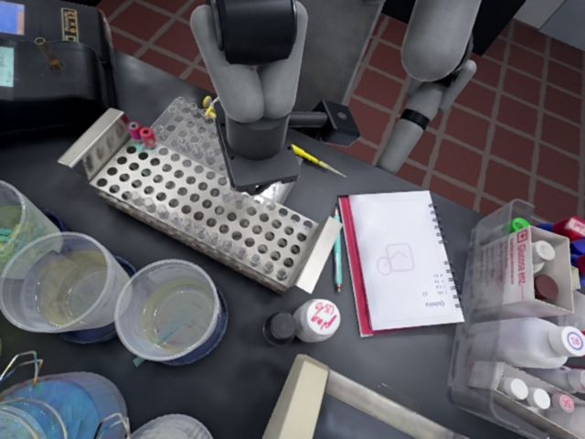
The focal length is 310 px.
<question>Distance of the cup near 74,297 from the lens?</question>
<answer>34.5 cm</answer>
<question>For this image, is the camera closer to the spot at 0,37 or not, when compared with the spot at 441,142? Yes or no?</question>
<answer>Yes</answer>
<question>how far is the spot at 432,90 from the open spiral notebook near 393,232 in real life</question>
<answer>38.2 cm</answer>
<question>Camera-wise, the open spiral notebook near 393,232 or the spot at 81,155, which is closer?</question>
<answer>The spot at 81,155</answer>
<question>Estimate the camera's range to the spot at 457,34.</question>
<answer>39.5 cm</answer>
